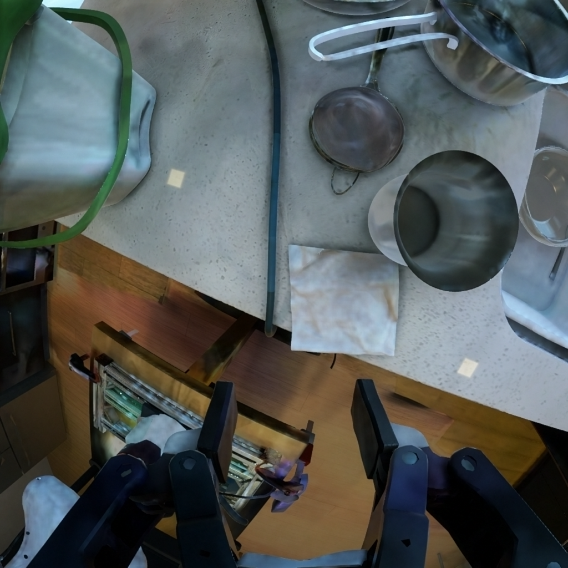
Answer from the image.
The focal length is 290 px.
Next, the distance between the tall steel cup near [462, 247] and point [140, 298].
Options: 157.8 cm | 74.0 cm
Answer: 157.8 cm
The small mesh strainer near [352, 125] from the white paper towel near [339, 292], distance?
Options: 37.2 cm | 17.3 cm | 8.1 cm | 3.8 cm
Answer: 17.3 cm
More than 9 cm between the camera and the tall steel cup near [462, 247]?
Options: Yes | No
Answer: Yes
what depth is point [481, 146] at
Options: 51.9 cm | 12.3 cm | 25.3 cm | 106.5 cm
Answer: 25.3 cm
Please tell me the depth of the steel pot near [502, 55] as seen from the camera.
Options: 9.6 cm | 44.8 cm | 20.7 cm
Answer: 20.7 cm
the camera and the small mesh strainer near [352, 125] less than 10 cm apart?
Options: No | Yes
Answer: No
what depth is point [275, 87] at
Options: 42.5 cm | 27.5 cm | 65.6 cm | 101.4 cm
Answer: 27.5 cm
